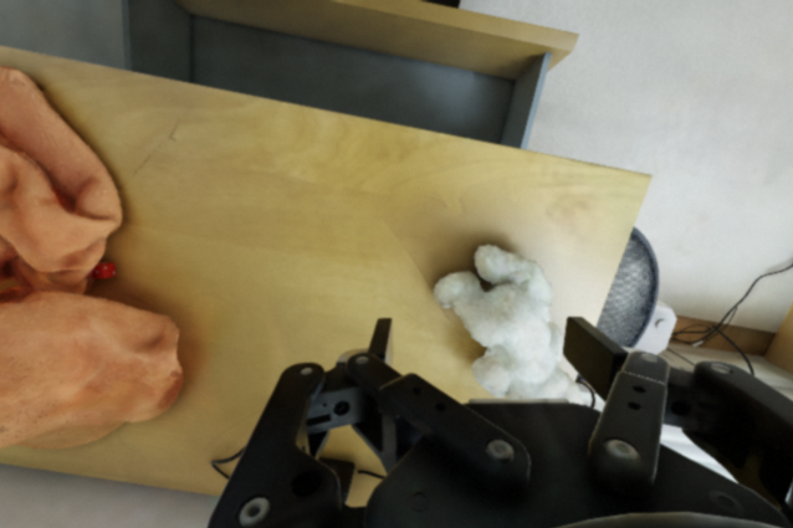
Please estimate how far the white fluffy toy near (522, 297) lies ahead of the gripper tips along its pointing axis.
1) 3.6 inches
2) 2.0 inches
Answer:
1
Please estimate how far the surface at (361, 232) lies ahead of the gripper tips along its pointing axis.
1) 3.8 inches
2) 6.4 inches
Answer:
2
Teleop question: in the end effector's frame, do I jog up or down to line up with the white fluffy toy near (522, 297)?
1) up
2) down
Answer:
2
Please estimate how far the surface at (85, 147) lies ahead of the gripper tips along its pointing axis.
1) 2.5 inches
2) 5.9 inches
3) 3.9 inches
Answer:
2
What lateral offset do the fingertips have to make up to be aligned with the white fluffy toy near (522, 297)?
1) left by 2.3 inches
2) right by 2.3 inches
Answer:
2
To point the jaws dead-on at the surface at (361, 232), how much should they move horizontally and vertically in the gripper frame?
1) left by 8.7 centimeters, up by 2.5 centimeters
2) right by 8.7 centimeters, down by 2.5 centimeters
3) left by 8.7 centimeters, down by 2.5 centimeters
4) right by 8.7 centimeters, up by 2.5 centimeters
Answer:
1
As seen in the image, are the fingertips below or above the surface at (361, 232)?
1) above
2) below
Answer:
2
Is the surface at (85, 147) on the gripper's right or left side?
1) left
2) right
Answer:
1
